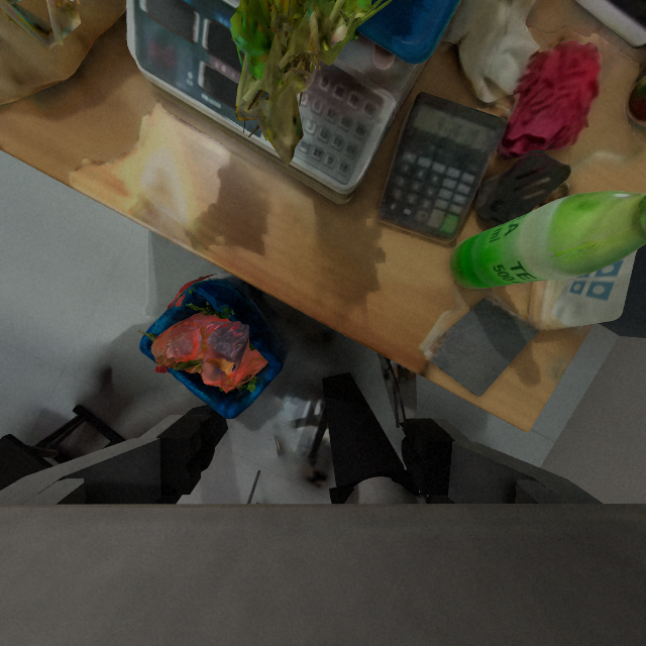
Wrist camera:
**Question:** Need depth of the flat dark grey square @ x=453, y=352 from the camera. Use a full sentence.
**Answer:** The flat dark grey square @ x=453, y=352 has a depth from the camera of 34.8 cm.

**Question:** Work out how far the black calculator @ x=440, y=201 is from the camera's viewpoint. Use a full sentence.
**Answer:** The scene depth at the black calculator @ x=440, y=201 is 31.6 cm.

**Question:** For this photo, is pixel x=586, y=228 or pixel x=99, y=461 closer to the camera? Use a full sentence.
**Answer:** Between pixel x=586, y=228 and pixel x=99, y=461, the lens is nearest to pixel x=99, y=461.

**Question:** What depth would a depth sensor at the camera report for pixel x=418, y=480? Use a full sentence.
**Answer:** The depth of pixel x=418, y=480 is 7.3 cm.

